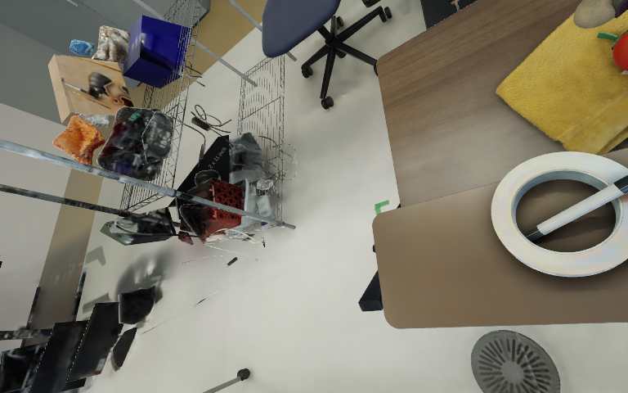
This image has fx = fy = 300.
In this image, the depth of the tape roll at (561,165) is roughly 281 millimetres.
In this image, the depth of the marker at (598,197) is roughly 254 millimetres.
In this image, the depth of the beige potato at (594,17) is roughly 333 millimetres.
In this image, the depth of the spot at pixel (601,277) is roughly 263 millimetres.
